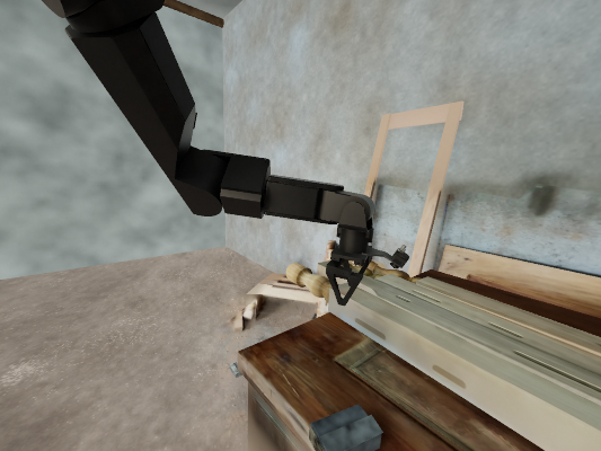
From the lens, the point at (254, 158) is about 545 millimetres away.
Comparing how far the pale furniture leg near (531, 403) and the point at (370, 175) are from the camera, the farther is the point at (370, 175).
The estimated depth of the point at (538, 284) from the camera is 1246 millimetres.
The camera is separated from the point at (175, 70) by 364 millimetres.
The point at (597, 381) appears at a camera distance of 422 millimetres.
